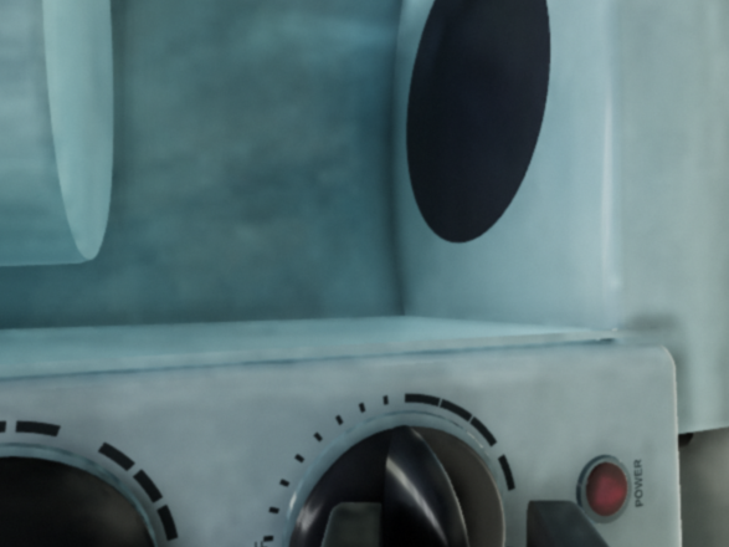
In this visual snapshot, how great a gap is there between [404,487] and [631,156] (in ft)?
0.26

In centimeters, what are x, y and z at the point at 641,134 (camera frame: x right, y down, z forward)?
(5.6, -2.8, 10.9)

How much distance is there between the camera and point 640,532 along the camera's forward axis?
102 millimetres

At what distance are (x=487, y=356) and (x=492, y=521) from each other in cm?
2.7

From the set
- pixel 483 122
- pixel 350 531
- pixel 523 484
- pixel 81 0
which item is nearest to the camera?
pixel 350 531

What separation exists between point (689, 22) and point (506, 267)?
6.7cm

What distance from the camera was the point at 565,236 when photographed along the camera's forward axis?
119mm

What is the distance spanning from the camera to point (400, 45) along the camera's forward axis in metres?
0.21

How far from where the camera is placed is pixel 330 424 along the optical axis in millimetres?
84

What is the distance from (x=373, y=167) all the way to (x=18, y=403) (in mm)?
163

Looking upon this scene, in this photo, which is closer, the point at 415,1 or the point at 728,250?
the point at 728,250

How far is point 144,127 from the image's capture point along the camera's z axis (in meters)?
0.19

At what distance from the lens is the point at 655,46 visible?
0.361ft

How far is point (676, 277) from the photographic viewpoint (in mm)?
111

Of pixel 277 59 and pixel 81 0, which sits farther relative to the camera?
pixel 277 59

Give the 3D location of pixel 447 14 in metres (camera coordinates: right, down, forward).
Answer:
(0.026, -0.081, 0.172)

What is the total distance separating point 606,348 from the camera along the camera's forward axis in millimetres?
104

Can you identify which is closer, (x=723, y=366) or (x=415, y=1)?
(x=723, y=366)

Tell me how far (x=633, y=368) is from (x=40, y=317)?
0.16 meters

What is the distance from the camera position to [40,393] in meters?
0.07

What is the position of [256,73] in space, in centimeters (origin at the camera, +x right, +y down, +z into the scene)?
(-3.8, -7.1, 20.0)

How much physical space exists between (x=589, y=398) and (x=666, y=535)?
0.109ft

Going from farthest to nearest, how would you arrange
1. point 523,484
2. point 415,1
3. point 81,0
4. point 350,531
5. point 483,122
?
point 415,1 → point 483,122 → point 81,0 → point 523,484 → point 350,531
